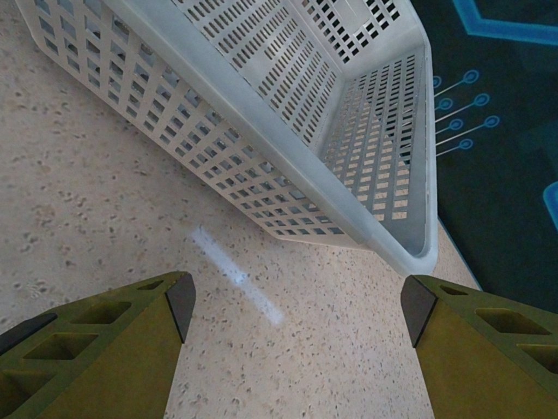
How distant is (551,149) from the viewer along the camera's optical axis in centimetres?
37.5

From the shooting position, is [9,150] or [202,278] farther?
[202,278]

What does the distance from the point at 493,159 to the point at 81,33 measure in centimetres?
51.6

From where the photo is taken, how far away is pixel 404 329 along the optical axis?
0.31m

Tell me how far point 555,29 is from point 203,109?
0.43 meters

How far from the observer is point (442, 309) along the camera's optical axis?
2.75 inches

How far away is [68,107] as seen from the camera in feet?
0.48

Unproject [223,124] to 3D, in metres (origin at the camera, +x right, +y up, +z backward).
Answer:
(-0.024, 0.036, -0.112)

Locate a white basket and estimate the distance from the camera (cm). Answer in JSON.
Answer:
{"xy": [416, 234], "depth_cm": 15.6}

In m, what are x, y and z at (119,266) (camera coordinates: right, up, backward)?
(-0.084, -0.030, -0.141)

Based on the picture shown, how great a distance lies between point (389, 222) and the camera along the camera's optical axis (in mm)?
173

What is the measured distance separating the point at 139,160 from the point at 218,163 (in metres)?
0.06

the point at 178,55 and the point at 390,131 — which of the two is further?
the point at 390,131

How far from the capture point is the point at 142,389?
6.6 centimetres

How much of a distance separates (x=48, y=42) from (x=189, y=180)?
101mm

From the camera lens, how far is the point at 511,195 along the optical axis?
0.43 metres

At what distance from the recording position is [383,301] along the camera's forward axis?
0.30 meters

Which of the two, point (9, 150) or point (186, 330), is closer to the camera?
point (186, 330)
